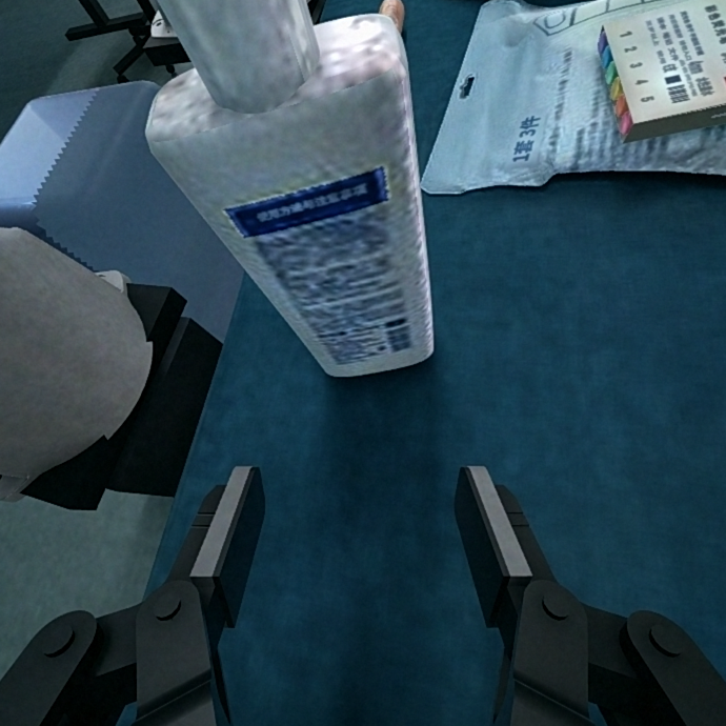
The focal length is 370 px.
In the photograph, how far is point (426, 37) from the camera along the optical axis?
382 mm

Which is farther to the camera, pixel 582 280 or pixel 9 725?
pixel 582 280

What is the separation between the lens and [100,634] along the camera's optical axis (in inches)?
2.86

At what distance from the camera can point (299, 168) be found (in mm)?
106

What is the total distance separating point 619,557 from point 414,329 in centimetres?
15.2

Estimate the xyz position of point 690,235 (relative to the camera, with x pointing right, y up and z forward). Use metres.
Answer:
(0.208, 0.081, 0.243)

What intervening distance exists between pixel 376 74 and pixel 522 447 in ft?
0.63

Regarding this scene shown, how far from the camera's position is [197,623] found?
0.239ft

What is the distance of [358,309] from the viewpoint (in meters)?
0.17

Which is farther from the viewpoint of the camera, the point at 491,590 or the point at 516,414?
the point at 516,414

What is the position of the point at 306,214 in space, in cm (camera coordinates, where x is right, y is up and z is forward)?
(-1.8, 4.8, 12.1)

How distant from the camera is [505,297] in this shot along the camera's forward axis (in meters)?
0.25

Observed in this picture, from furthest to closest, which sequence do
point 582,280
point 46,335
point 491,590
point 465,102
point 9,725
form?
point 465,102
point 582,280
point 46,335
point 491,590
point 9,725

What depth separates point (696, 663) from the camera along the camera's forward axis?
6.9 centimetres

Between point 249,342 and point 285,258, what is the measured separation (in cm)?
15.5

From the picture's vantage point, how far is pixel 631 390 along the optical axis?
0.21 metres

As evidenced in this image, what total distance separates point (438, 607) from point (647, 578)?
0.10m

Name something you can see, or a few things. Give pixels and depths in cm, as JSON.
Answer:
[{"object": "white bottle", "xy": [283, 177], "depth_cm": 10.8}, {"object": "marker pack", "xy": [706, 58], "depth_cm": 23.4}]
